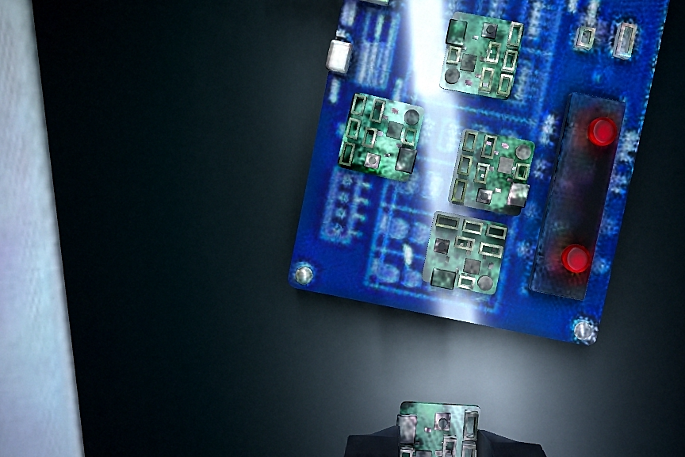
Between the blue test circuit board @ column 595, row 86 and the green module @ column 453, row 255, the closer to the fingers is the green module.
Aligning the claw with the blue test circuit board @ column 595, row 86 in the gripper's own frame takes 51 mm right and 103 mm up.
